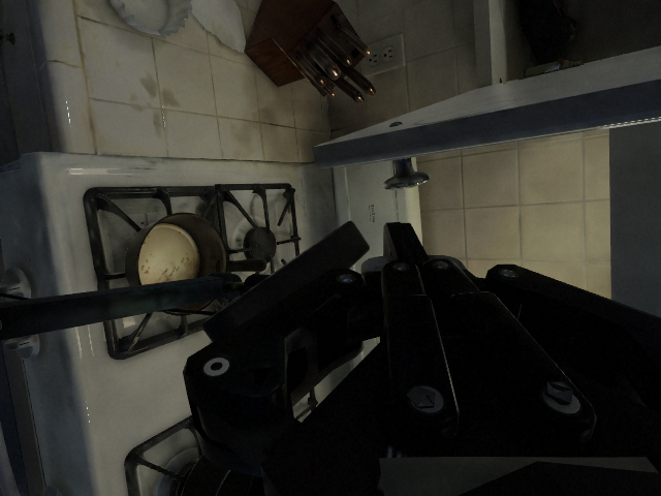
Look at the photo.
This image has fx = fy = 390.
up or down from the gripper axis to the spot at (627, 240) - down
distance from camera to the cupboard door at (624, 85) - 0.159 meters
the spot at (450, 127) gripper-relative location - right by 0.033 meters, then up by 0.039 meters, then forward by 0.053 meters
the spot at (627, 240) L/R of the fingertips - right
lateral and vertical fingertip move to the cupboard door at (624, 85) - right by 0.090 meters, then up by 0.061 meters
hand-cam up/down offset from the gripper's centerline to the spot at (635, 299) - down by 0.105 meters
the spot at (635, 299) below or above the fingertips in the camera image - below
